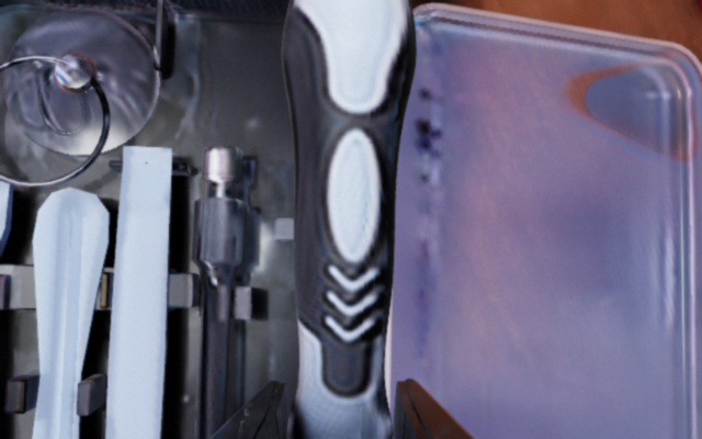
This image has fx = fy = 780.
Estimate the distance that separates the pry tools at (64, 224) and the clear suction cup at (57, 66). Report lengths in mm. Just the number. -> 32
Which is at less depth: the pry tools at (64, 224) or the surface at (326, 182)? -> surface at (326, 182)
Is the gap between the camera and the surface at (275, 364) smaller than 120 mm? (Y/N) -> N
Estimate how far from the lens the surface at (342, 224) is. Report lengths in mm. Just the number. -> 109
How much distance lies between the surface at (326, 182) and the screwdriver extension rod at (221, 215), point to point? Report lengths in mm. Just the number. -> 51
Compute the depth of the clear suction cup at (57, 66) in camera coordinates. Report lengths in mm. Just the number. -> 156
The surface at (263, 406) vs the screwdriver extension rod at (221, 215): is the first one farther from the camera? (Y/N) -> N
